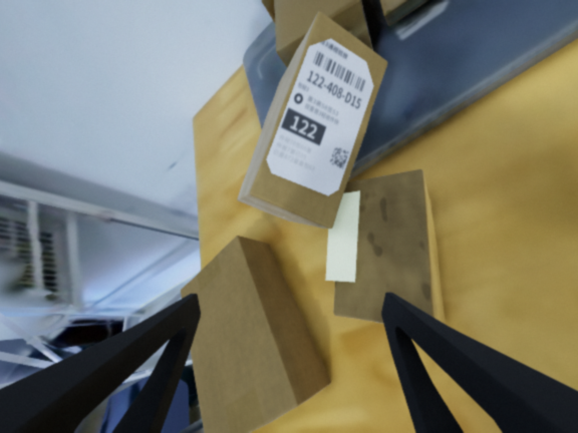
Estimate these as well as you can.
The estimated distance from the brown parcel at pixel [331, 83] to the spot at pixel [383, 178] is 0.092 m.
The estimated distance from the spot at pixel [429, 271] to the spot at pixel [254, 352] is 0.182 m.
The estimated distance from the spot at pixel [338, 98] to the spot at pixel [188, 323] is 0.195 m.
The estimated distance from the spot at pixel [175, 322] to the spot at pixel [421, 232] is 0.160 m.
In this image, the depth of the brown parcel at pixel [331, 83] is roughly 0.191 m.
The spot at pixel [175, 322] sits 0.090 m from the camera.
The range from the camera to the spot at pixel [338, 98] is 0.193 m.
